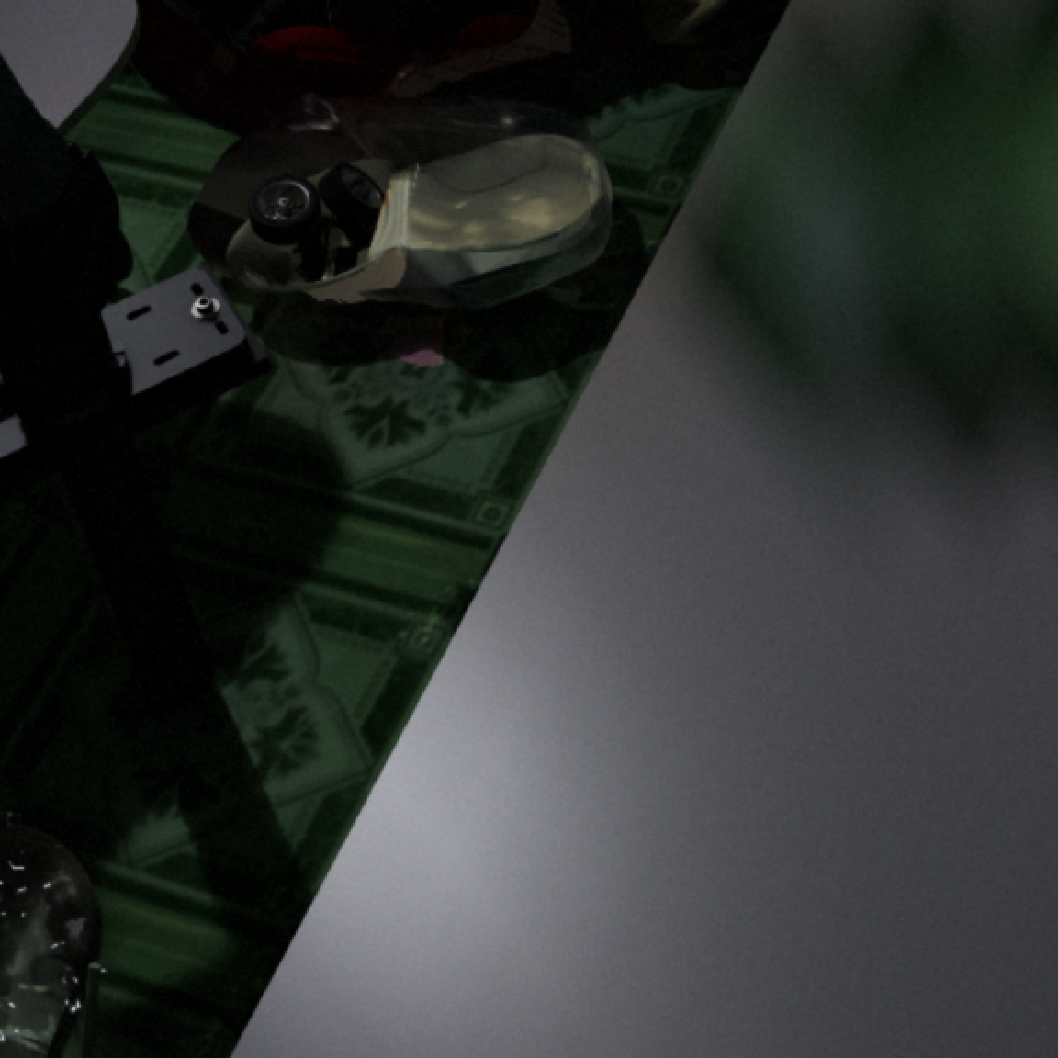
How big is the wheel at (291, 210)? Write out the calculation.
Real size ~ 4.9 cm
Edges: (248, 210), (321, 210)
Apparent size = 321 - 248 = 73 px
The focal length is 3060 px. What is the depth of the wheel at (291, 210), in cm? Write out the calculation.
Distance from the camera = focal length * real size / apparent size = 3060 * 4.9 / 73 = 205.4 cm
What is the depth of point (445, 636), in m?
1.88
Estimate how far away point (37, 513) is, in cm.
200.5
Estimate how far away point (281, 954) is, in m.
1.76
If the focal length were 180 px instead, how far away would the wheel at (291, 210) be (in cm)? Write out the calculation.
Distance from the camera = focal length * real size / apparent size = 180 * 4.9 / 73 = 12.1 cm
